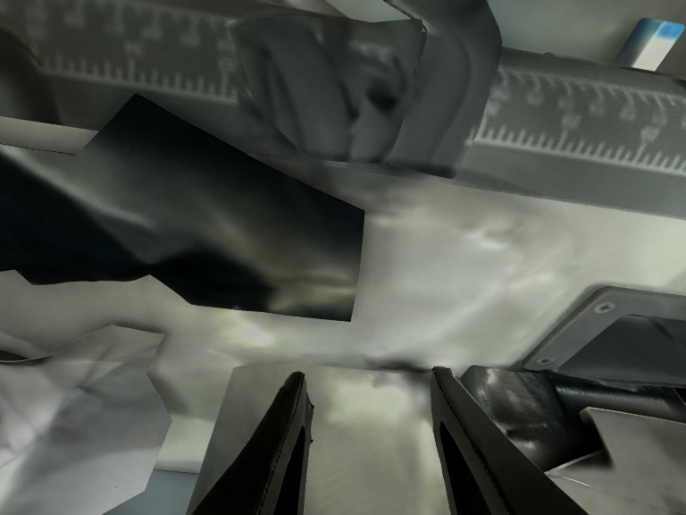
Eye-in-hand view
From the hand's current position, the grey plate @ (654, 348) is to the right.
In the left-right direction, the black cloth scrap @ (306, 240) is displaced from the claw by 0.021 m to the left.
The forward distance from the fingertips along the gripper's axis to the black cloth scrap @ (306, 240) is 0.034 m.
Measured in the wrist cam image, the black cloth scrap @ (306, 240)'s vertical distance from the end effector's aim line is 0.032 m up.
The gripper is lined up with the spot at (287, 251) once it moves 0.028 m to the left and 0.027 m up.
To center the spot at (484, 164) on the tool axis, the gripper moves 0.036 m to the right and 0.057 m up.
The camera's distance to the spot at (287, 251) comes out to 0.114 m.
